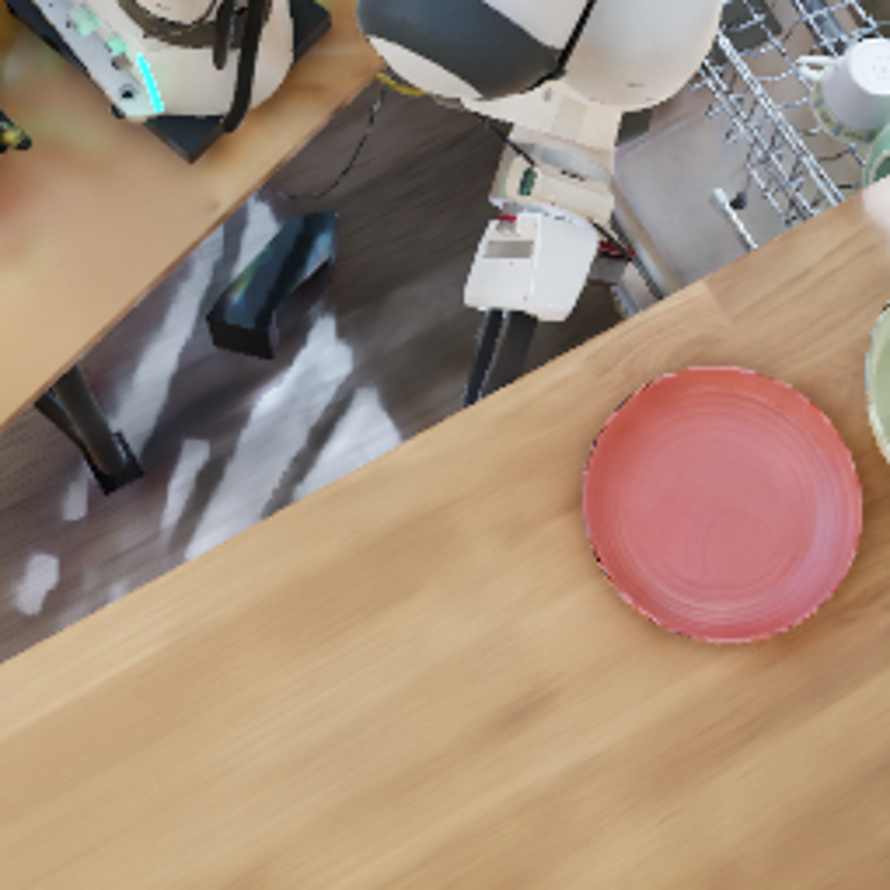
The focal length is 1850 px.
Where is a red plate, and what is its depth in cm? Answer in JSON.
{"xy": [752, 542], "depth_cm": 129.7}
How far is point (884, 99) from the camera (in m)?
1.61
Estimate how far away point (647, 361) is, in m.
1.34
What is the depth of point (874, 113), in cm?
162.7
